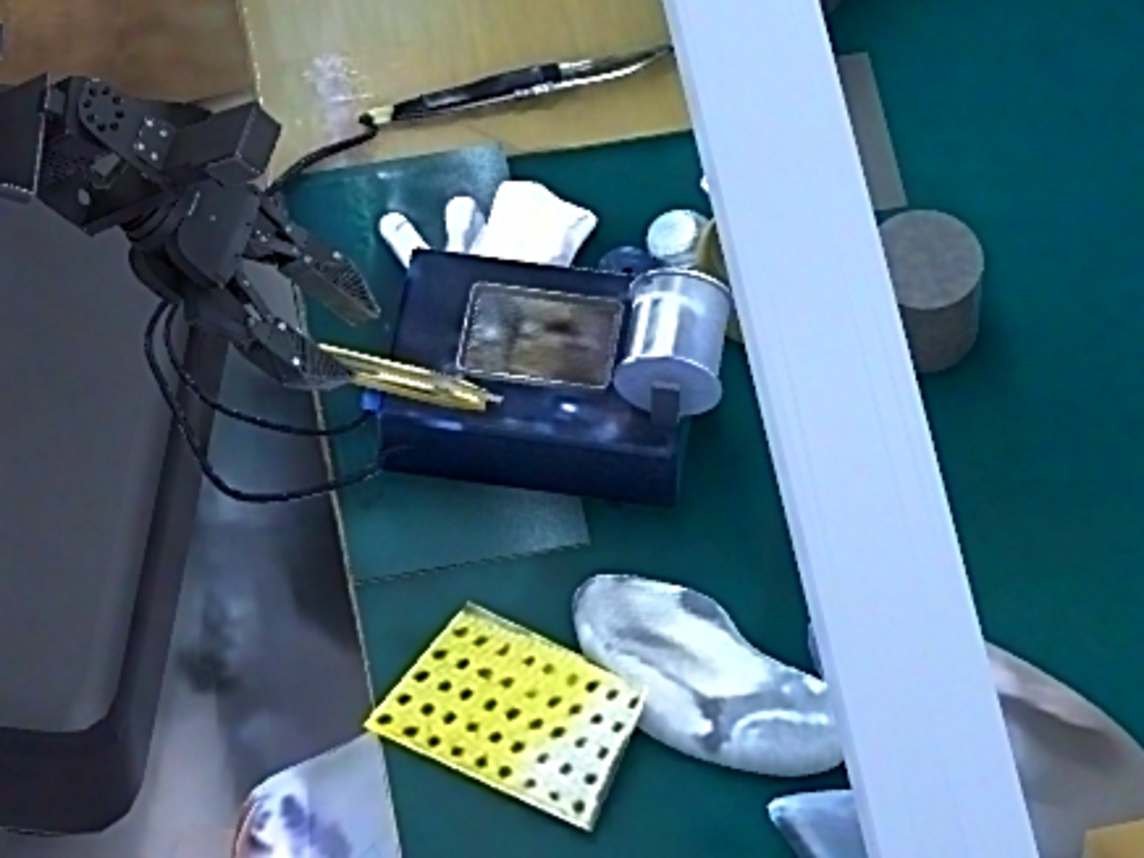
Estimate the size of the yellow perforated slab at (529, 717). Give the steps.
Actual size ≈ 15.2 cm
Opposite edges: (415, 664), (621, 760)
Size in the image = √((621 − 415)² + (760 − 664)²) = 227 px
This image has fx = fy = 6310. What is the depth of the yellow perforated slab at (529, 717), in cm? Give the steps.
Depth = focal length × actual size ÷ size in the image = 6310 × 15.2 ÷ 227 = 422.5 cm
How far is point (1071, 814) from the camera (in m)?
4.02
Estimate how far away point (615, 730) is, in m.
4.01
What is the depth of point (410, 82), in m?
4.32
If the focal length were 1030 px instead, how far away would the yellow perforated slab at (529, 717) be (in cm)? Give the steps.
Depth = focal length × actual size ÷ size in the image = 1030 × 15.2 ÷ 227 = 69.0 cm
